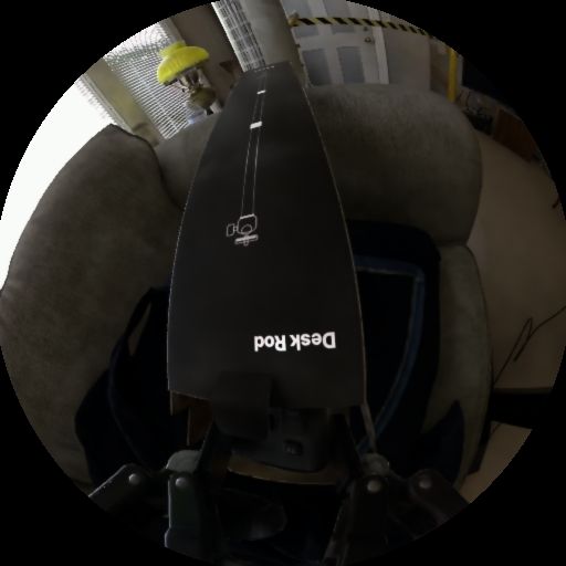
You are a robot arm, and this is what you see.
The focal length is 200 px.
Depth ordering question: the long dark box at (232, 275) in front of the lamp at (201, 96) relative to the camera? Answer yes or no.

yes

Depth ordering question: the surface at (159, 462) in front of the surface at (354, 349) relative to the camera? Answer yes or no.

no

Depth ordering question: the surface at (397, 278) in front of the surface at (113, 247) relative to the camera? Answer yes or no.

yes

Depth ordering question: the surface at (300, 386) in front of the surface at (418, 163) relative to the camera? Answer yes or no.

yes

